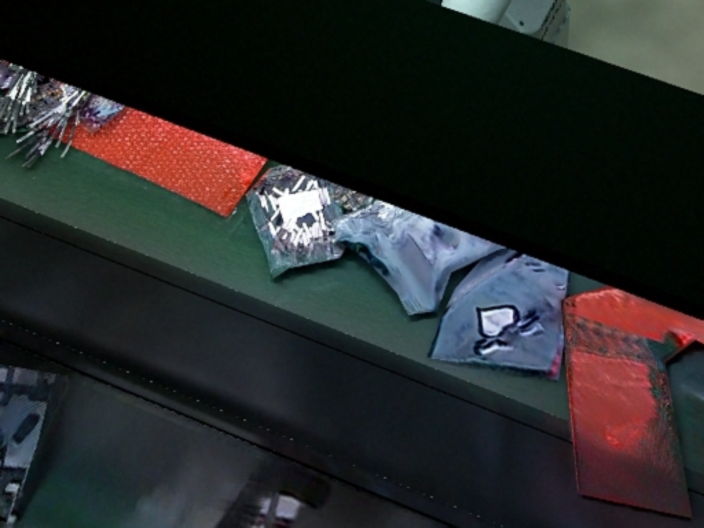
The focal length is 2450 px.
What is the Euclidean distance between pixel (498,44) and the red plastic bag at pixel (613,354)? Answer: 0.9 meters
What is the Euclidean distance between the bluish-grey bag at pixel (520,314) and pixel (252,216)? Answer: 0.5 meters
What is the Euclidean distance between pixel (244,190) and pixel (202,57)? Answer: 1.0 meters
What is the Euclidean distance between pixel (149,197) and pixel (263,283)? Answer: 0.3 meters
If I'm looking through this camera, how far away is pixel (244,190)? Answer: 4.2 meters
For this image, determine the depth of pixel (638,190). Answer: 3.1 meters
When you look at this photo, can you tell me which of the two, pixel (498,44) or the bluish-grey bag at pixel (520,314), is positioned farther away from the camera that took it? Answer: The bluish-grey bag at pixel (520,314)
